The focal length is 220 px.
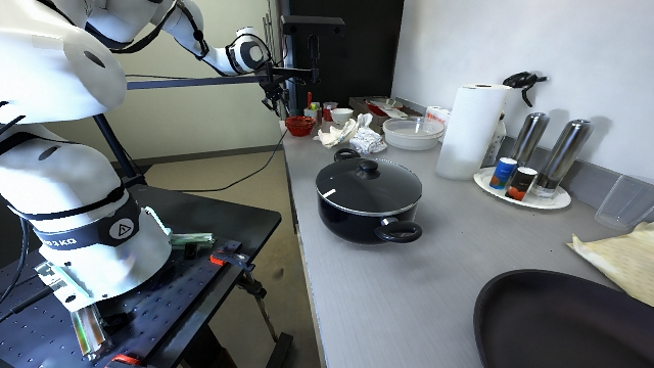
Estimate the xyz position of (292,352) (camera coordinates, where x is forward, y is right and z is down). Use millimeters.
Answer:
(1105, -174, 854)

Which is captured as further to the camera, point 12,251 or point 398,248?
point 12,251

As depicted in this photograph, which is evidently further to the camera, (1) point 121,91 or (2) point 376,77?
(2) point 376,77

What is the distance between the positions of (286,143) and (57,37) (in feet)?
2.66

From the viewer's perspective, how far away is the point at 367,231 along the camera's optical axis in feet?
1.45

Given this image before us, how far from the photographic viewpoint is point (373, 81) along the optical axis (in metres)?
1.46

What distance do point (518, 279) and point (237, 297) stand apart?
143.0cm

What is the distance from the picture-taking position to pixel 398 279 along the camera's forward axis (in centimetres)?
41.9

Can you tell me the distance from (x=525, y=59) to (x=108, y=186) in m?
1.14

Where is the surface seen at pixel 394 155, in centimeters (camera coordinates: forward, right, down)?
(89.6, 28.0, -11.6)

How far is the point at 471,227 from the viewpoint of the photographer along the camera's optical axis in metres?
0.54

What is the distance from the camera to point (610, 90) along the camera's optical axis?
546 mm

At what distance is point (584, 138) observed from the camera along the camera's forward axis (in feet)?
1.73

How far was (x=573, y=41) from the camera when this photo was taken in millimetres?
598

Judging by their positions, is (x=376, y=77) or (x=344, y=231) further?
(x=376, y=77)

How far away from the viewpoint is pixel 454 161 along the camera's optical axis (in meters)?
0.70

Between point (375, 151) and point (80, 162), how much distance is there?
83.2 centimetres

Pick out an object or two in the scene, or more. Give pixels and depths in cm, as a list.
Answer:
- clear plastic round dish (431, 143): 92.3 cm
- white paper towel roll (460, 150): 68.0 cm
- black pot (365, 228): 43.7 cm
- clear drinking glass (623, 201): 49.1 cm
- red bowl (297, 120): 117.5 cm
- glass lid (362, 188): 45.9 cm
